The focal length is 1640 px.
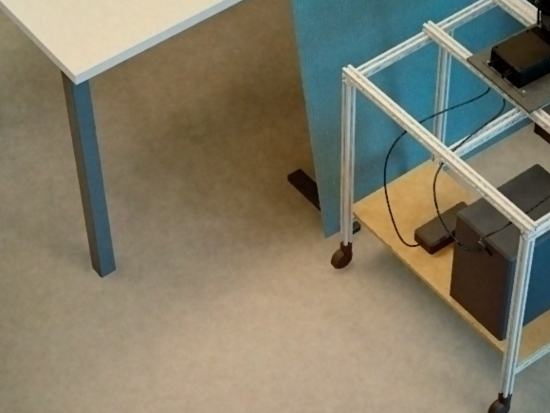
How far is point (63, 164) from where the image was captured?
3.93m

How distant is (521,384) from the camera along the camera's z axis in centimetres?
347.1

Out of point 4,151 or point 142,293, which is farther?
point 4,151

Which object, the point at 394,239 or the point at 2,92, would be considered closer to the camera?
the point at 394,239

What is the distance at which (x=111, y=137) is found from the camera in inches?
156.92

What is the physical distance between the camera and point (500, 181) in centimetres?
386.2

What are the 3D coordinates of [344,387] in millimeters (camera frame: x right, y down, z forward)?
(148, 384, 3475)

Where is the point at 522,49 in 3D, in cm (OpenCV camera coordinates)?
(48.3, -30.6, 320.9)

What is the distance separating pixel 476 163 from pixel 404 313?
49.0 centimetres

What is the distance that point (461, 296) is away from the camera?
3370 millimetres

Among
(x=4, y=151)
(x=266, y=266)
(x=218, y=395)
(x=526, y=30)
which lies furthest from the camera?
(x=4, y=151)

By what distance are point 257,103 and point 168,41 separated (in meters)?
0.33

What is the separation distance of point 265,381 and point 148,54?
42.05 inches

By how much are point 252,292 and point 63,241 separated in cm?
46.5

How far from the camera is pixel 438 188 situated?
361.8 cm

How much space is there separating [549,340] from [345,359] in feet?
1.48

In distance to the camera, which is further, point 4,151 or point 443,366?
point 4,151

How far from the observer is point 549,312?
338.1cm

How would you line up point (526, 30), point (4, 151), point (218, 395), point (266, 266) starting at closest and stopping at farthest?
1. point (526, 30)
2. point (218, 395)
3. point (266, 266)
4. point (4, 151)

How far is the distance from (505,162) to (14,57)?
1275mm

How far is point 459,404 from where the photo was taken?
3440 millimetres

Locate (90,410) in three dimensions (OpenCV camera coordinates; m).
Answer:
(-0.388, 0.429, 3.449)

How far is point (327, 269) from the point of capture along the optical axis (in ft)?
12.12
